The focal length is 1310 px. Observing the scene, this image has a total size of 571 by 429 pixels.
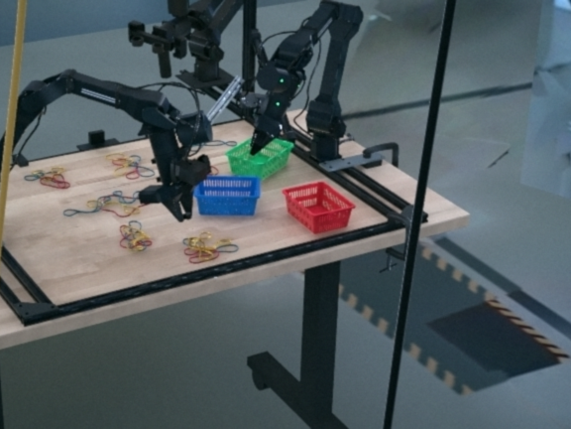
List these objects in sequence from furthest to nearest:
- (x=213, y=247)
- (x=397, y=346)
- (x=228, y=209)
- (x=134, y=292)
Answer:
(x=228, y=209)
(x=213, y=247)
(x=134, y=292)
(x=397, y=346)

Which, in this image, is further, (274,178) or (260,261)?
(274,178)

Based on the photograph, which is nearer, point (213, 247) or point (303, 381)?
point (213, 247)

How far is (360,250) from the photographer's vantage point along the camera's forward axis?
2.971m

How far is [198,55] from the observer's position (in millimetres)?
3780

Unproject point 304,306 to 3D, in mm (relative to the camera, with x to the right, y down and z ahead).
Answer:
(52, 248, 3542)

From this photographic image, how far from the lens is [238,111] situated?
3604mm

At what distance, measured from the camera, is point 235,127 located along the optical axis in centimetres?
354.1

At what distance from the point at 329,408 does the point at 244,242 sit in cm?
87.9

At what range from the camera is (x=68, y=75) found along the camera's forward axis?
105.35 inches

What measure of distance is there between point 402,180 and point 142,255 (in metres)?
0.748

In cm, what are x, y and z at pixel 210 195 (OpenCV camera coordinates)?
(-17.9, -4.6, 312.9)

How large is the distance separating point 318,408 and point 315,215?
2.839ft

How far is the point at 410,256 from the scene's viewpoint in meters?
1.170

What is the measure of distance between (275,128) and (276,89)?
0.088m

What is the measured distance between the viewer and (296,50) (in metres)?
3.009

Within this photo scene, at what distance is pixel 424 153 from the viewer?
113.0cm
